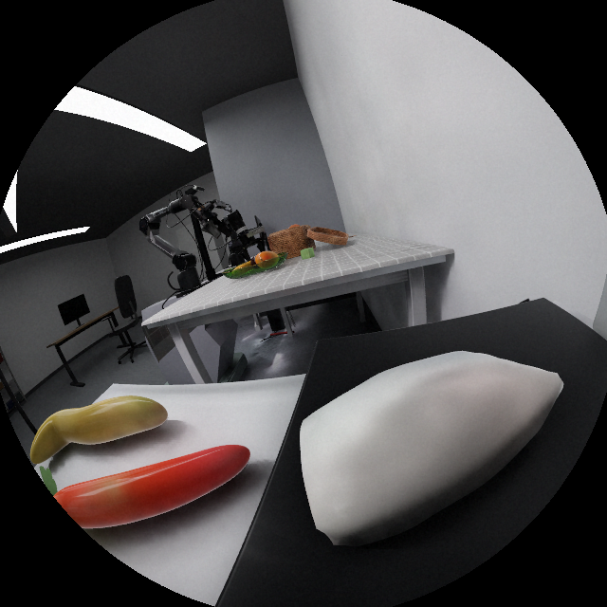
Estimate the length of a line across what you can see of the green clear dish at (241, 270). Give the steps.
True size: about 21.9 cm
Opposite edges: (224, 275), (286, 258)
Size in the image = sqrt((286 - 224)^2 + (275 - 258)^2) = 64 px
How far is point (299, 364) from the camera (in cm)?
148.6
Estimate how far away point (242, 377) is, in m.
1.481
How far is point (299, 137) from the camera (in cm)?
195.2
